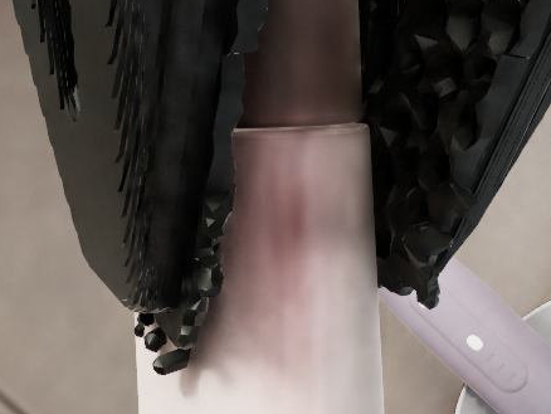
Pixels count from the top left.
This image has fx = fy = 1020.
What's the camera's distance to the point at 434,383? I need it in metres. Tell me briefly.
The point at 434,383 is at a depth of 0.400 metres.
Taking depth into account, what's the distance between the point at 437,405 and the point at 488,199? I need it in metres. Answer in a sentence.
The point at 437,405 and the point at 488,199 sit about 0.336 metres from each other.
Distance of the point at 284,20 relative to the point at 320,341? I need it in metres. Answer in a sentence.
The straight-line distance between the point at 320,341 and the point at 284,20 is 0.024 metres.
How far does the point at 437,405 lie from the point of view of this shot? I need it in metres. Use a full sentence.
The distance between the camera and the point at 437,405 comes out to 0.401 metres.
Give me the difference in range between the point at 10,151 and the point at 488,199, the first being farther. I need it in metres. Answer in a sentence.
The additional distance from the camera to the point at 10,151, beyond the point at 488,199, is 0.248 metres.
